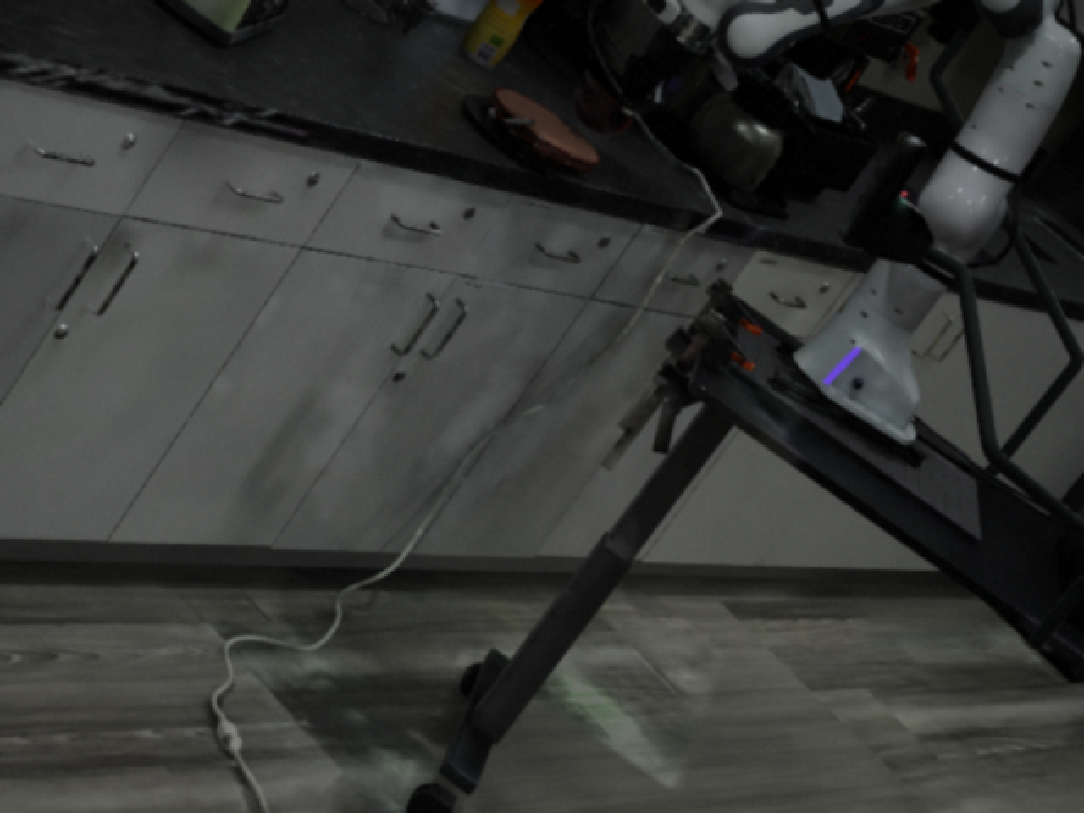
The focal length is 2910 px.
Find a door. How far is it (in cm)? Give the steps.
Pixel: (478, 363)
Opposite edges: (337, 550), (523, 286)
Size in the image = sqrt((523 - 337)^2 + (550 - 286)^2) = 323 px
Real size: about 55.1 cm
Distance from the camera = focal length * real size / size in the image = 2910 * 55.1 / 323 = 496.4 cm
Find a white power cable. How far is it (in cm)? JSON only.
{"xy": [227, 727], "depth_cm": 424.6}
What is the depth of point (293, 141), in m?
3.998
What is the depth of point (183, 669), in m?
4.373
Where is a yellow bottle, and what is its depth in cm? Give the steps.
Pixel: (505, 24)
Opposite edges: (478, 15), (514, 39)
Size in the image = sqrt((514 - 478)^2 + (39 - 15)^2) = 43 px
Real size: about 7.2 cm
Distance from the camera = focal length * real size / size in the image = 2910 * 7.2 / 43 = 487.3 cm
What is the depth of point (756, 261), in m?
5.154
